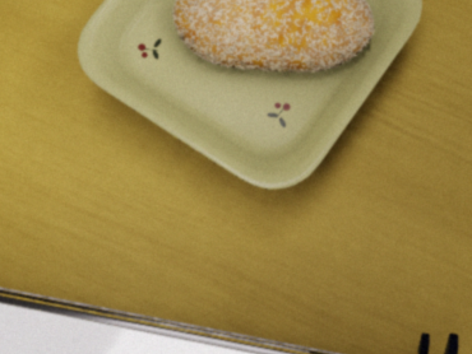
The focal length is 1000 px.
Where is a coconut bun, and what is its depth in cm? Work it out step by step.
Position in the image: (271, 8)
Edge pixels: (173, 6), (374, 23)
Apparent size = sqrt((374 - 173)^2 + (23 - 6)^2) = 202 px
Physical size: about 11.1 cm
Depth = focal length * physical size / apparent size = 1000 * 11.1 / 202 = 55.0 cm
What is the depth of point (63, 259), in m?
0.618
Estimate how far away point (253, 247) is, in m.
0.616
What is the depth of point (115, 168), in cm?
63.0
